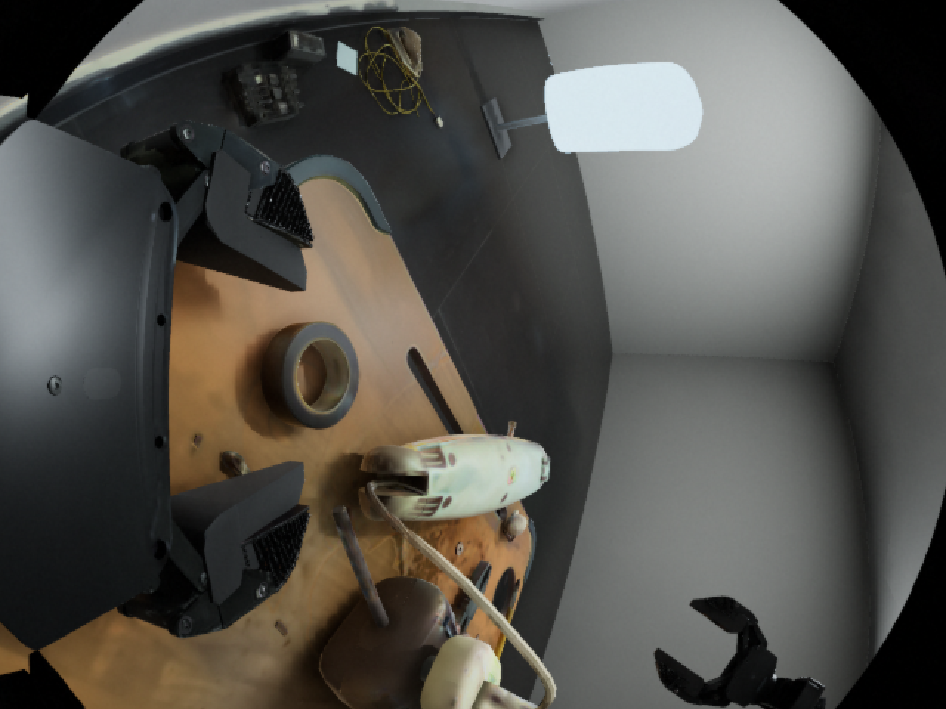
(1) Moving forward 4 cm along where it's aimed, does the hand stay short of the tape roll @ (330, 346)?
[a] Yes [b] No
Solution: [b] No
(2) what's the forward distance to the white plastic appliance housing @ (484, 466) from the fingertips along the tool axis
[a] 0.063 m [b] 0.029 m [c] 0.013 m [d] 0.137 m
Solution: [d] 0.137 m
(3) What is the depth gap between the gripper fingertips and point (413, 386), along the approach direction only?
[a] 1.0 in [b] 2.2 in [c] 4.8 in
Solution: [c] 4.8 in
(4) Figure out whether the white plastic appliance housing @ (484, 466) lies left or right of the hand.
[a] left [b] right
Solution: [b] right
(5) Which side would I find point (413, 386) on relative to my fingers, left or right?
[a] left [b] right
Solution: [b] right
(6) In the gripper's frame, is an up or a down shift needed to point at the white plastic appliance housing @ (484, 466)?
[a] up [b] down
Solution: [b] down
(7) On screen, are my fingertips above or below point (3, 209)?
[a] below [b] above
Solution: [a] below
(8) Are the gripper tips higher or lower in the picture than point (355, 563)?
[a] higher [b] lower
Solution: [a] higher
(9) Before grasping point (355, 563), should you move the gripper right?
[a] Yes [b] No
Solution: [a] Yes
